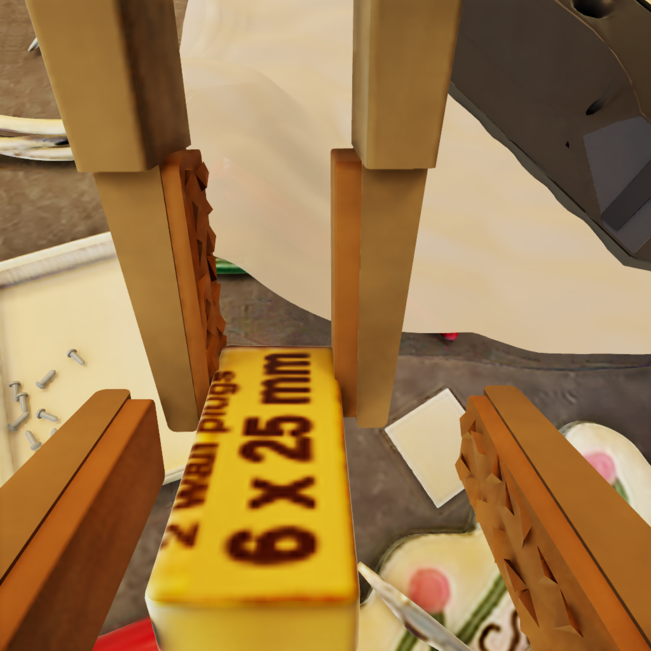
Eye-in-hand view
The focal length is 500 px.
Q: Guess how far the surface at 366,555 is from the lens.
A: About 0.187 m.
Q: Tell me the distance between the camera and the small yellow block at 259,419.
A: The small yellow block at 259,419 sits about 0.058 m away.
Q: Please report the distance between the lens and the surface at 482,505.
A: Somewhere near 0.055 m.
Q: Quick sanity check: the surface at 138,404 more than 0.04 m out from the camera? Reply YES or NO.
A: YES
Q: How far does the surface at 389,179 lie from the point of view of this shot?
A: Approximately 0.054 m.
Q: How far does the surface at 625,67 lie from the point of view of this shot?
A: That's 0.192 m.
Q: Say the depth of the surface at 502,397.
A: Roughly 0.060 m.
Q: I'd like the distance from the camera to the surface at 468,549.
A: It's about 0.180 m away.
